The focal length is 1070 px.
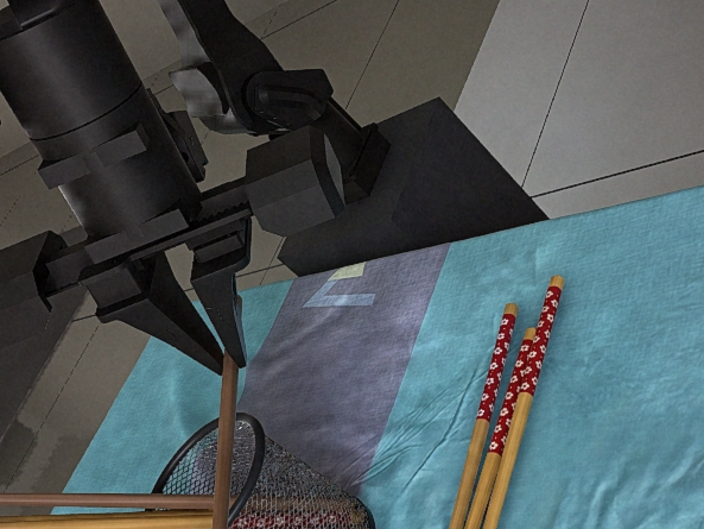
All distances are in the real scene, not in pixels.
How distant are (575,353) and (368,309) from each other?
21.5 centimetres

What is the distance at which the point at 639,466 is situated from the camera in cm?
50.9

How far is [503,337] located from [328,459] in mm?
147

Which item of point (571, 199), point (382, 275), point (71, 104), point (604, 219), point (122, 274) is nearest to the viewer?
point (71, 104)

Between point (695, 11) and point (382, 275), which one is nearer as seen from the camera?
point (382, 275)

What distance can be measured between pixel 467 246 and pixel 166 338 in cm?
27.2

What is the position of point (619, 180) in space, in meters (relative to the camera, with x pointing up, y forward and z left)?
(0.152, 1.908, -0.481)

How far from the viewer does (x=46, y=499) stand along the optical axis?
1.850 ft

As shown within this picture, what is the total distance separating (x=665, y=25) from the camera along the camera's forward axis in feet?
6.93

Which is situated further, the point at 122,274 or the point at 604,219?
the point at 604,219

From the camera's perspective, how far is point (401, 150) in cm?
89.9

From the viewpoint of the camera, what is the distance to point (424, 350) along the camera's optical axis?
0.69 meters

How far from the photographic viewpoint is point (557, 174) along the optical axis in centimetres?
205.4

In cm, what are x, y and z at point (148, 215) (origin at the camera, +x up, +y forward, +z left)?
(2.2, 49.2, 9.3)

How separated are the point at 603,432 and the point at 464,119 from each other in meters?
1.96

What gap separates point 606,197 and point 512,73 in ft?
2.03

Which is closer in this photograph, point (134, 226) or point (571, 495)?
point (134, 226)

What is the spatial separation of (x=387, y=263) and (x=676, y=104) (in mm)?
1301

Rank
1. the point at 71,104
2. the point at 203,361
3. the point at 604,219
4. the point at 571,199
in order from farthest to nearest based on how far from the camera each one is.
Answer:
the point at 571,199 → the point at 604,219 → the point at 203,361 → the point at 71,104

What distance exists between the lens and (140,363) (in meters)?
0.99

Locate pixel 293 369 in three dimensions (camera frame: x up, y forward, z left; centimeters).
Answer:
(-7.7, 78.9, 4.3)

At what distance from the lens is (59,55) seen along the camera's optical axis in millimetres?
455

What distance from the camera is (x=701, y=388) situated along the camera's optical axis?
0.51m
